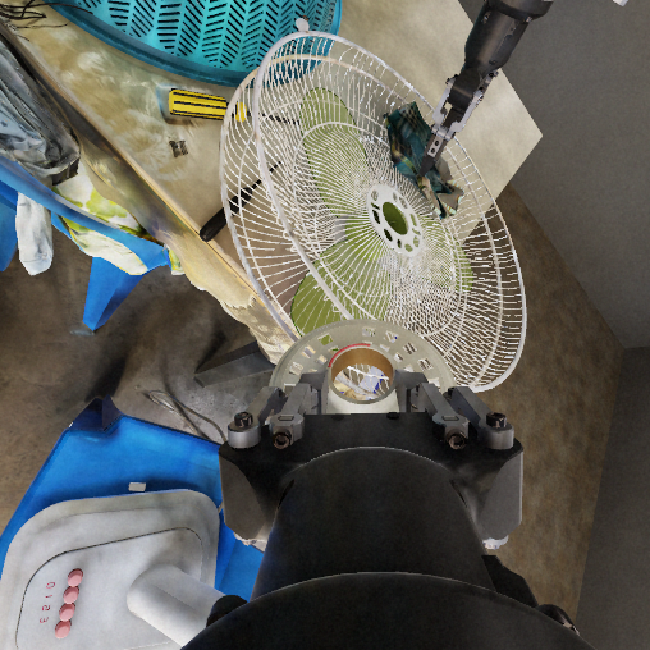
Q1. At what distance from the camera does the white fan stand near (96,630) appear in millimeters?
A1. 509 millimetres.

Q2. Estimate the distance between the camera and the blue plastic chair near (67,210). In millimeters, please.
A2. 347 millimetres.

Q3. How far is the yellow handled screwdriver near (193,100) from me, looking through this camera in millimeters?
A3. 405 millimetres.

